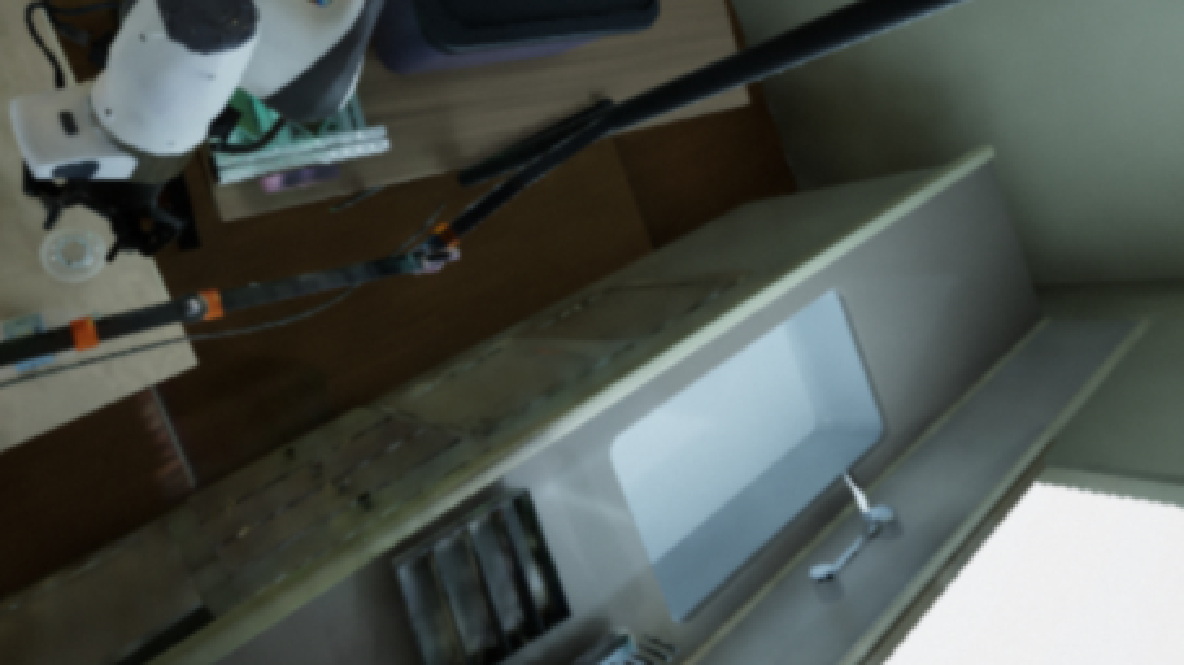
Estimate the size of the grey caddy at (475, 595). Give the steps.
Physical size ≈ 23.4 cm
Endpoints: (413, 633), (550, 551)
Size in pixels = √((550 - 413)² + (633 - 551)²) = 160 px
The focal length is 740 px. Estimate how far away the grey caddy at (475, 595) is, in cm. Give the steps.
Depth = focal length × physical size / size in pixels = 740 × 23.4 / 160 = 108.2 cm
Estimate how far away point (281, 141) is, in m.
1.14
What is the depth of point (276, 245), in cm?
190.4
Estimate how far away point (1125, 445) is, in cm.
146.0
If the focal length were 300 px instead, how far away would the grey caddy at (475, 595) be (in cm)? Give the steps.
Depth = focal length × physical size / size in pixels = 300 × 23.4 / 160 = 43.9 cm
